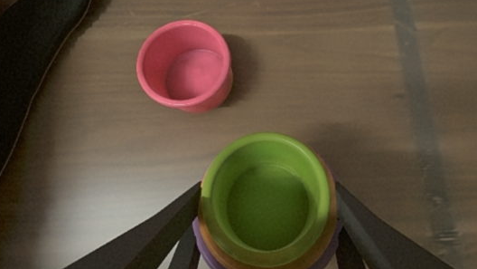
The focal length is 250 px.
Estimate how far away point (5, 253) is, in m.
0.186
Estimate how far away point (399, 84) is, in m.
0.218
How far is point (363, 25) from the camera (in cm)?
23.1
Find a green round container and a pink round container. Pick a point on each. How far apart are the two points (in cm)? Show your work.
Green round container: at (259, 216), depth ≈ 12.2 cm
Pink round container: at (177, 51), depth ≈ 21.4 cm
Gap in the image plane ≈ 12.8 cm
Depth gap = 21.4 - 12.2 = 9.2 cm
Distance = sqrt(gap in the image plane^2 + depth gap^2) = sqrt(12.8^2 + 9.2^2) = 15.8 cm
